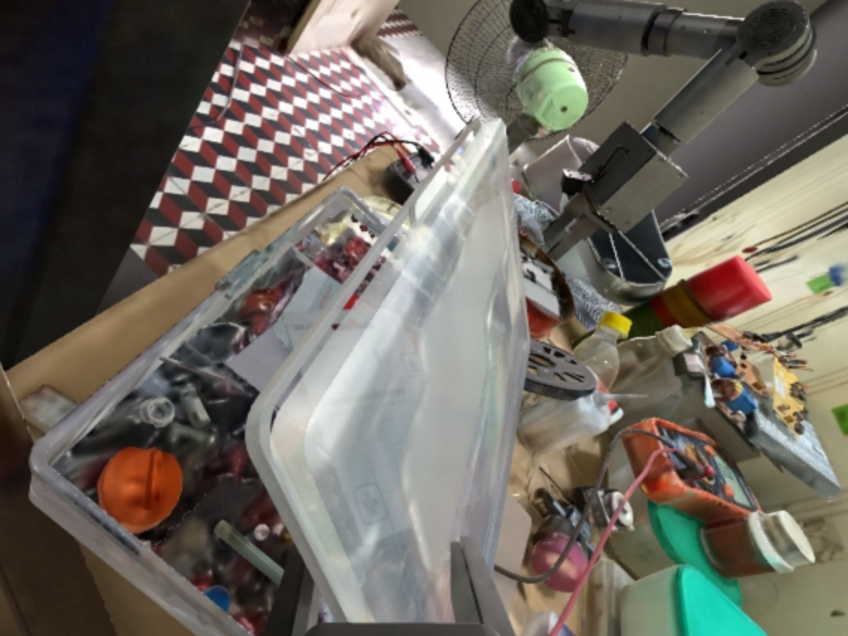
What's the distance to the pale green rod from the camera position? Answer in millimeters. Just the number.

188

Does the long brown bar at pixel (x=54, y=621) lie closer than 100 mm to the tips of the claw? Yes or no?

no

Would the surface at (x=262, y=596) remain out ahead of the end effector after it moves 66 mm forward? Yes or no?

no

Estimate the distance between the fingertips and the surface at (x=529, y=384). Answer in millimeters. Just the number.

373

In the end effector's frame, what is the left/right and up/down move toward the surface at (x=262, y=596)? Answer in millimeters. Just the number. Count left and up as positive.

[46, -52]

The pale green rod sideways from the fingers: how far? Answer in millimeters. Just the number. Positive means left.

56

